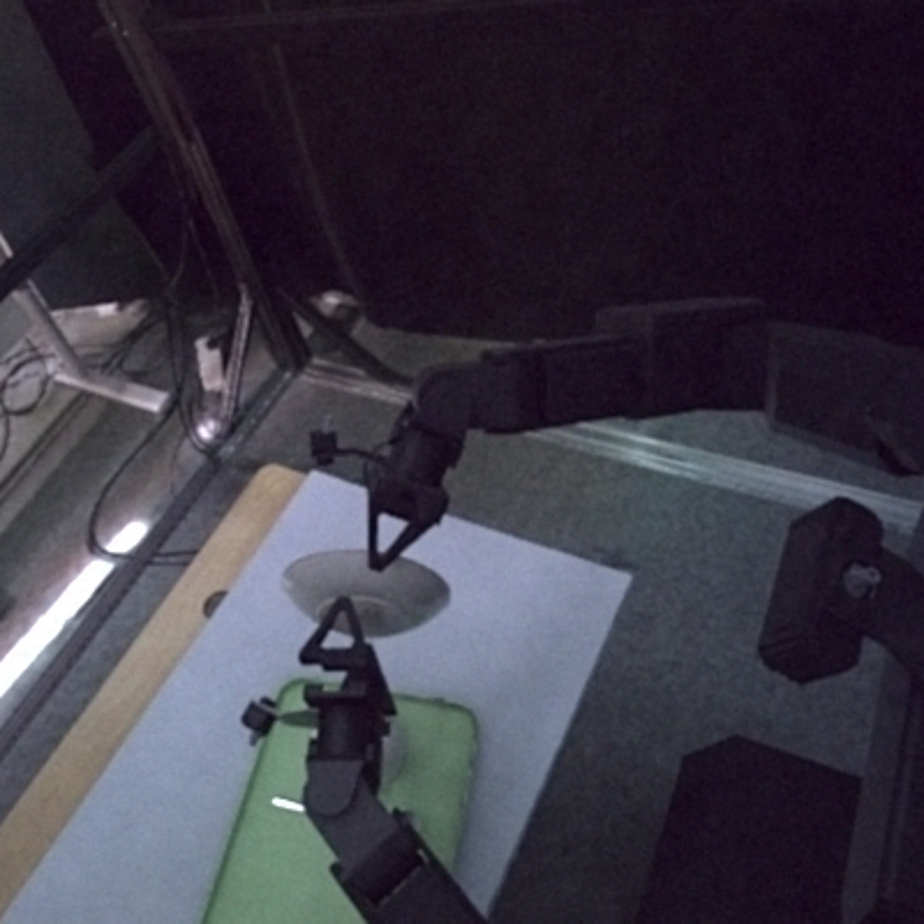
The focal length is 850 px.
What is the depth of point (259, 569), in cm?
122.6
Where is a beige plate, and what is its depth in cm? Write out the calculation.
Position in the image: (416, 590)
Edge pixels: (282, 579), (445, 608)
Size in the image = √((445 - 282)² + (608 - 579)²) = 166 px
Physical size ≈ 17.3 cm
Distance = focal length × physical size / size in the image = 850 × 17.3 / 166 = 88.6 cm
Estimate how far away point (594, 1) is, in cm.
127.5
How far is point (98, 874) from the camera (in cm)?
100.6
